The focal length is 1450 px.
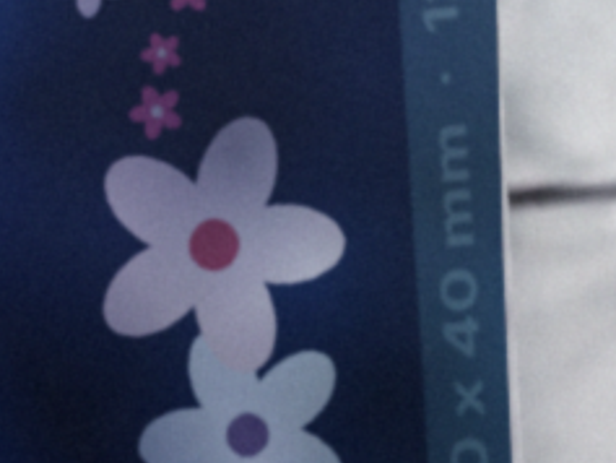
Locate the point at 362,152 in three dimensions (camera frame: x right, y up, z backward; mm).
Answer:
(5, 8, -141)

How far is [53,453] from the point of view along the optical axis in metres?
0.14

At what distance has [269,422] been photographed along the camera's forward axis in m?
0.14

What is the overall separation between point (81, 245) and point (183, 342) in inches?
0.53

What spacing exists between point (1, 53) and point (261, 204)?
0.03 meters

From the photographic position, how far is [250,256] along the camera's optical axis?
14.0cm

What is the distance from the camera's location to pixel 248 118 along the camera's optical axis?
141 millimetres

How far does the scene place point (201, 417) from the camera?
139 millimetres

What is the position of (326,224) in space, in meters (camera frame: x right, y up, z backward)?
(0.002, 0.001, -0.141)

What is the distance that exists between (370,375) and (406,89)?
2.8 cm

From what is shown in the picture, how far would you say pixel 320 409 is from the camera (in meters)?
0.14

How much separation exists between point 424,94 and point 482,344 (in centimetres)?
2.5

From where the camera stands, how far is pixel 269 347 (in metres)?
0.14

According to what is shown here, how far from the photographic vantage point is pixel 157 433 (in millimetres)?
139

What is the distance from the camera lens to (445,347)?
139 millimetres

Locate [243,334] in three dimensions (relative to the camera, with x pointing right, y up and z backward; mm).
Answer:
(-6, -10, -140)
